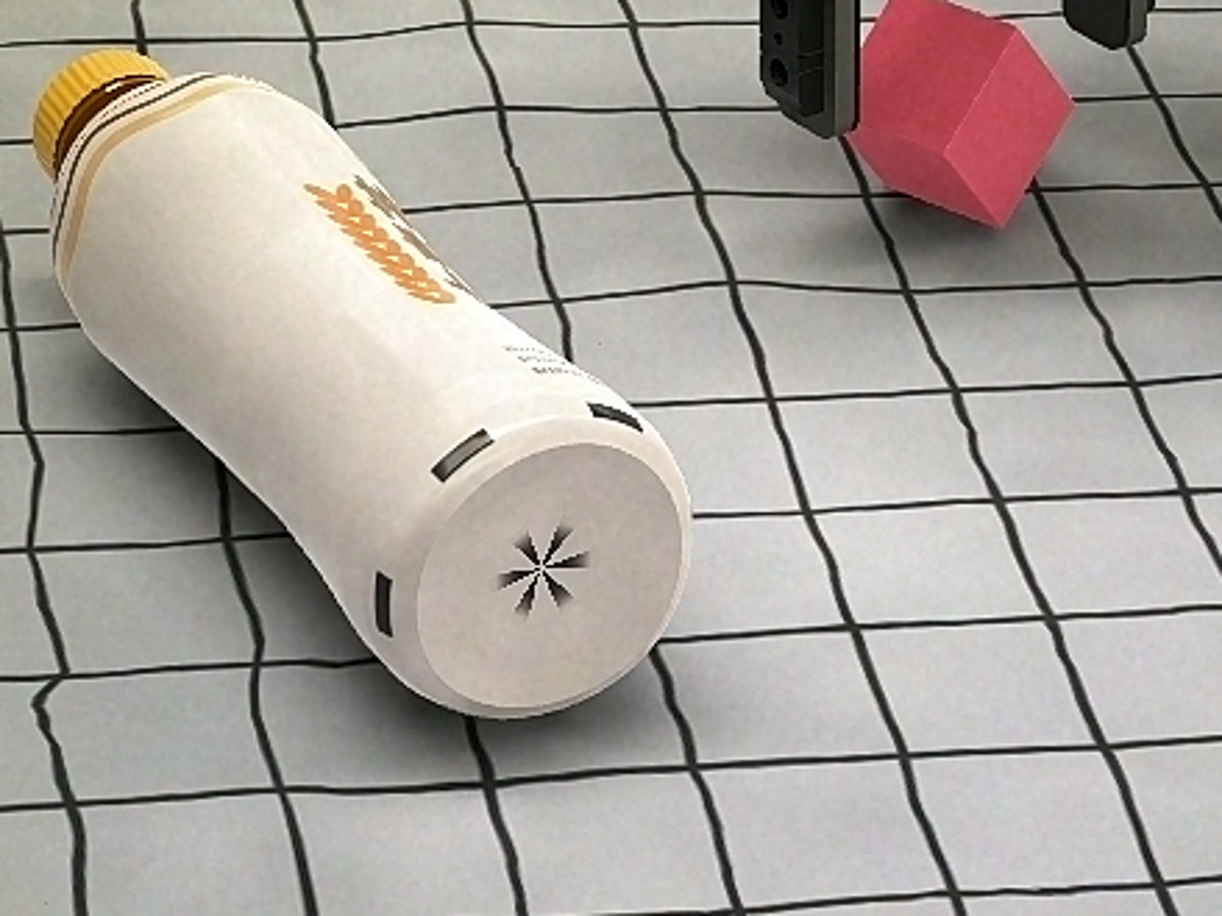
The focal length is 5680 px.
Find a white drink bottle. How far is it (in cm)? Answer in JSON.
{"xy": [491, 446], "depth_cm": 102.3}
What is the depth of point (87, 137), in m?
1.147
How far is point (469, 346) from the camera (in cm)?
105.2
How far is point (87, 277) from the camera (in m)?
1.136
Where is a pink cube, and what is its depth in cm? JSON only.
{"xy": [958, 137], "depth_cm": 122.7}
